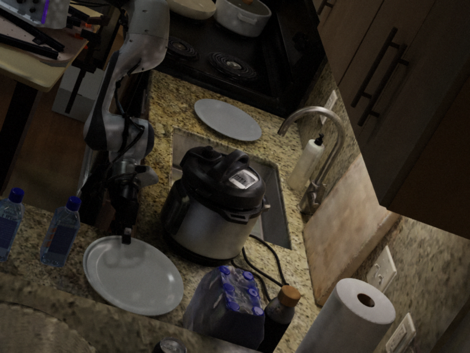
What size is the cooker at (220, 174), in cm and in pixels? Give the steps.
Real span ≈ 23.8 cm
Edges: (179, 164), (265, 185)
Span in pixels = √((265 − 179)² + (185 − 164)²) = 89 px
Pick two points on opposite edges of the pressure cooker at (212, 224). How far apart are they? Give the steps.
Real span ≈ 24.7 cm
Edges: (160, 212), (250, 233)
Span in pixels = √((250 − 160)² + (233 − 212)²) = 92 px
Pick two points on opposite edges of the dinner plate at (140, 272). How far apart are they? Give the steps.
Real span ≈ 26.4 cm
Edges: (83, 258), (183, 292)
Span in pixels = √((183 − 83)² + (292 − 258)²) = 106 px
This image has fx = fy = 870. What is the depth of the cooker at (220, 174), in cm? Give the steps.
Distance = focal length × real span / span in pixels = 870 × 23.8 / 89 = 232.7 cm
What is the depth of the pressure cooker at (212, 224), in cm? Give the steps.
Distance = focal length × real span / span in pixels = 870 × 24.7 / 92 = 233.6 cm
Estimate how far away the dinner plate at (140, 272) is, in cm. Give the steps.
Distance = focal length × real span / span in pixels = 870 × 26.4 / 106 = 216.7 cm
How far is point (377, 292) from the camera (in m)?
2.046
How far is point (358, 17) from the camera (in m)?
2.207
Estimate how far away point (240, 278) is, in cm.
204.3
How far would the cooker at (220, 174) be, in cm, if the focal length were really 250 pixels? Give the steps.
Distance = focal length × real span / span in pixels = 250 × 23.8 / 89 = 66.9 cm
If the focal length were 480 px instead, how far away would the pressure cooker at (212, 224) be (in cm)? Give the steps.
Distance = focal length × real span / span in pixels = 480 × 24.7 / 92 = 128.9 cm
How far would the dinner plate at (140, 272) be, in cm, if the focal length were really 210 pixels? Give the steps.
Distance = focal length × real span / span in pixels = 210 × 26.4 / 106 = 52.3 cm
